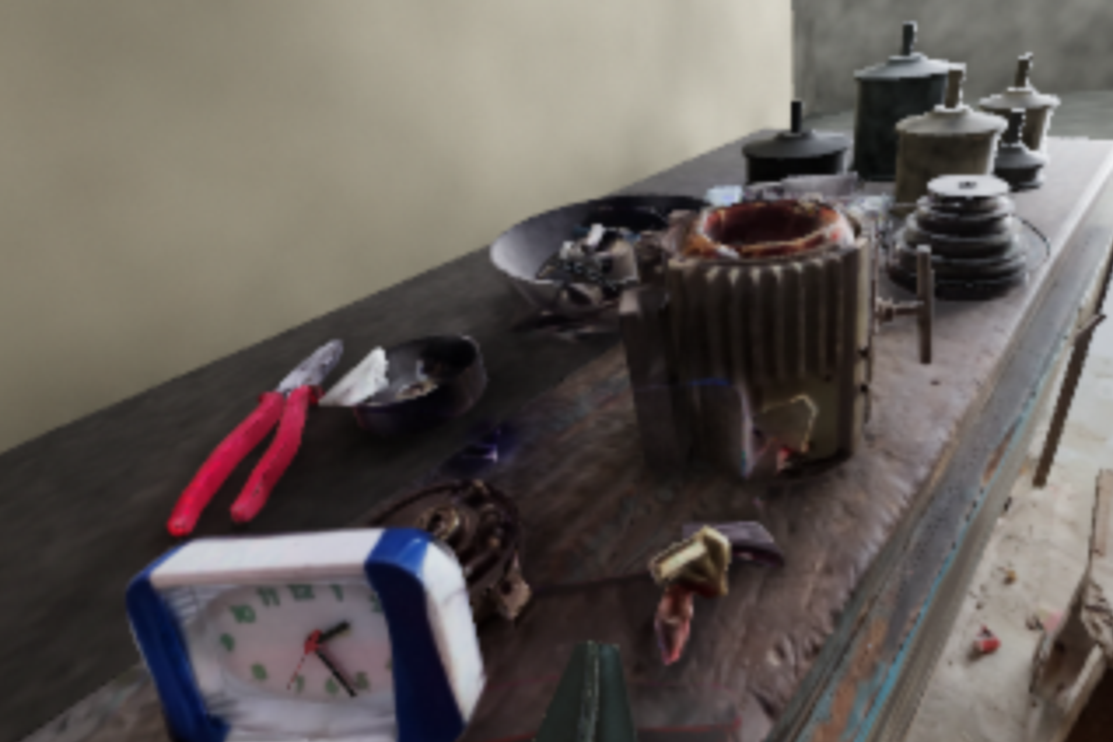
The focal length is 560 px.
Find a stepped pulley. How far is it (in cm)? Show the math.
Pixel: (978, 246)
Edges: (959, 175), (959, 300)
Size in the image = 300 - 175 = 125 px
True size ≈ 10.7 cm
Distance from the camera = focal length × true size / size in the image = 560 × 10.7 / 125 = 47.9 cm
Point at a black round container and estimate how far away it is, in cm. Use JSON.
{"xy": [421, 404], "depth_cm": 38.3}
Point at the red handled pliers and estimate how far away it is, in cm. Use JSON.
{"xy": [183, 519], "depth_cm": 33.7}
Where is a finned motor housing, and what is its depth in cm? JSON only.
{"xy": [789, 369], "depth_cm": 28.2}
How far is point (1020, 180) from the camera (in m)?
0.657
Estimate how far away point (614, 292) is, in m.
0.449
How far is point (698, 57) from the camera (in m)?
1.108
